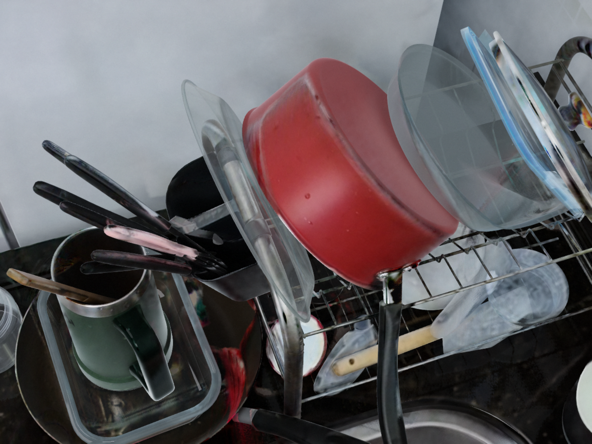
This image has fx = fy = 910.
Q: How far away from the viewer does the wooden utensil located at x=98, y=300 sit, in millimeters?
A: 826
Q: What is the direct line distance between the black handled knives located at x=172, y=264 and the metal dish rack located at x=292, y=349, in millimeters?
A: 119
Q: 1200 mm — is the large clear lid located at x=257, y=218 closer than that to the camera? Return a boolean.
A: True
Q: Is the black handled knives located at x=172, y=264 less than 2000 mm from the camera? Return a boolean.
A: True
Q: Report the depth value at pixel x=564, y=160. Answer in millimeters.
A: 734
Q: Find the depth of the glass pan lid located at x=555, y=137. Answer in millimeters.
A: 733
